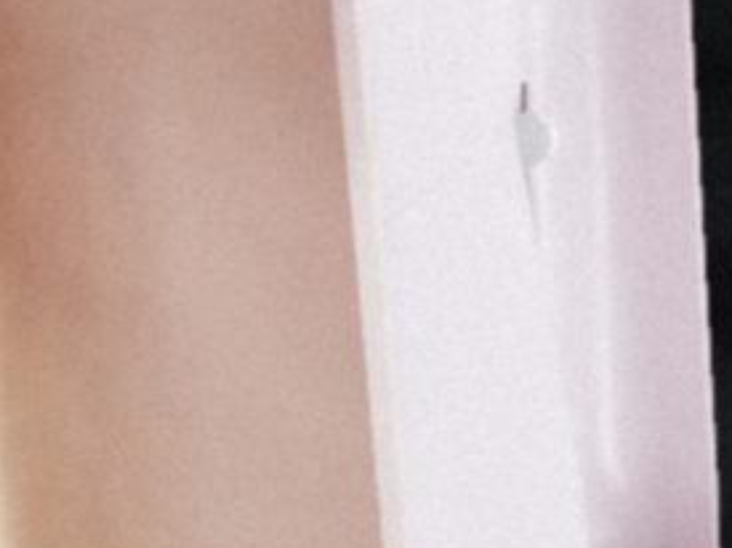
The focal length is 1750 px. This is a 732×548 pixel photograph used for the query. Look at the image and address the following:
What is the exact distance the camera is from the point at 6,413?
3.28 inches

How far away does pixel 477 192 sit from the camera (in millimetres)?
227

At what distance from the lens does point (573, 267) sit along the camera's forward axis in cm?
28.2

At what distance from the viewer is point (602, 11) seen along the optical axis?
27.7 centimetres

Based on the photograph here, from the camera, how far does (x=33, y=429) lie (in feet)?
0.268

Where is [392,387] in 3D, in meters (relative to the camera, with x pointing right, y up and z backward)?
(0.001, -0.005, -0.075)

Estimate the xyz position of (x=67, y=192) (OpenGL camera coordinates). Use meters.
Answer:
(-0.013, 0.004, -0.077)

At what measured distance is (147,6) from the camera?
2.89 inches

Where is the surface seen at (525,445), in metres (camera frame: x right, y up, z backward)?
(0.021, -0.023, -0.232)

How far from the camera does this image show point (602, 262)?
11.18 inches

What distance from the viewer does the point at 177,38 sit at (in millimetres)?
73

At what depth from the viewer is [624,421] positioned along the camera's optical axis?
289mm
